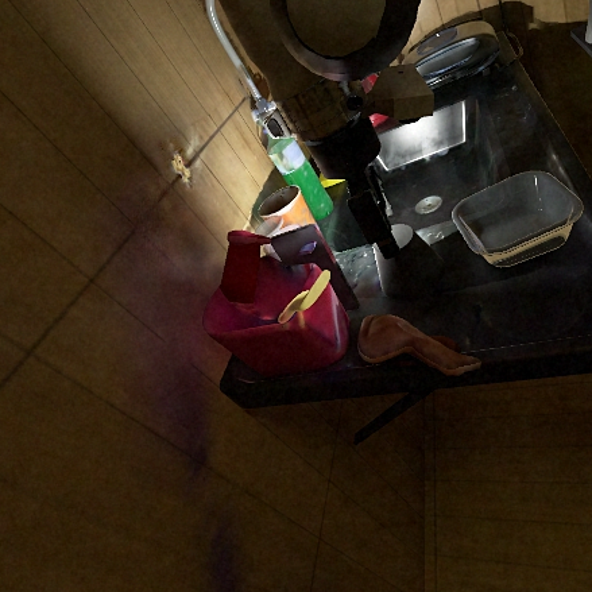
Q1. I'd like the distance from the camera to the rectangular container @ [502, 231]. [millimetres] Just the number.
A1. 502

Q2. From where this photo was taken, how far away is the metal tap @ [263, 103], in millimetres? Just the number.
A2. 753

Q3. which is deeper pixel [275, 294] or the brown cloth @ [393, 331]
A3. pixel [275, 294]

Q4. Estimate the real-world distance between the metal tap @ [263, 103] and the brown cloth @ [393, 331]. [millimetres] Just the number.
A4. 568

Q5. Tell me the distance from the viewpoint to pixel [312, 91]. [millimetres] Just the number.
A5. 350

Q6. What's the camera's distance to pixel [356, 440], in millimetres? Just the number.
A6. 843

